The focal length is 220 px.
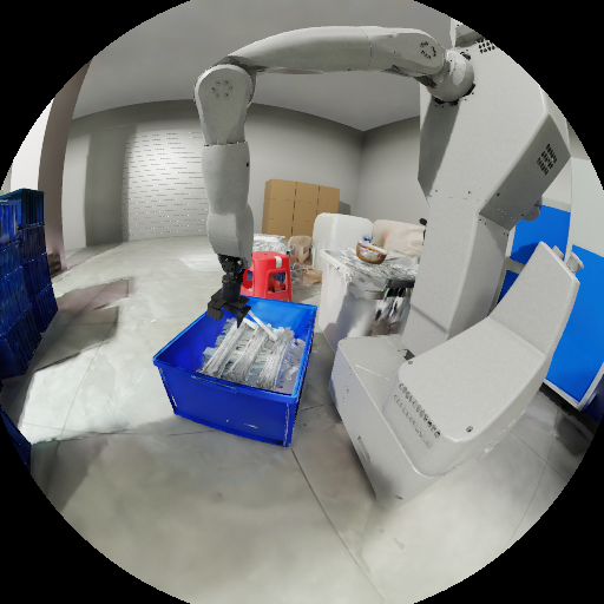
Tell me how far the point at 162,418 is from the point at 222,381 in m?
0.343

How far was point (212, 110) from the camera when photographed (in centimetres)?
27.0

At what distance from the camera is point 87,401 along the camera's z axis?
488mm

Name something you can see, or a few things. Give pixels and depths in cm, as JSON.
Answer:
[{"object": "blue plastic crate", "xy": [214, 396], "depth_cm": 51.8}]

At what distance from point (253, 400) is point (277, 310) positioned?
50.3 centimetres

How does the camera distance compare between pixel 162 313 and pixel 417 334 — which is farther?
pixel 162 313

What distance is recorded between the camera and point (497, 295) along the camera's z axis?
40.95 inches

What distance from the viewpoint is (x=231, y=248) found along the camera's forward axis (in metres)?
0.502

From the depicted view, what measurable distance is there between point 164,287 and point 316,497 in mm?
1774

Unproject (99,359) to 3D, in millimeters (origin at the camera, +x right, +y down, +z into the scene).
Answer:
(-943, 267, 704)

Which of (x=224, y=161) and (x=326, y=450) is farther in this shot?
(x=326, y=450)

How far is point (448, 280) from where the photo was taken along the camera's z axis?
1.368 ft

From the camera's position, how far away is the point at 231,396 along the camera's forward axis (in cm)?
50.4

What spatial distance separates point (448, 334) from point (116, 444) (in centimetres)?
97.1

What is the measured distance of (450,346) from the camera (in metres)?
0.361

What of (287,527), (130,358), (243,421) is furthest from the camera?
(130,358)

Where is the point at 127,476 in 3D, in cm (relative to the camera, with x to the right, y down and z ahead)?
(-47.1, 47.1, 33.1)

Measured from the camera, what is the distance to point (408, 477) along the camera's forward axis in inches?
11.23
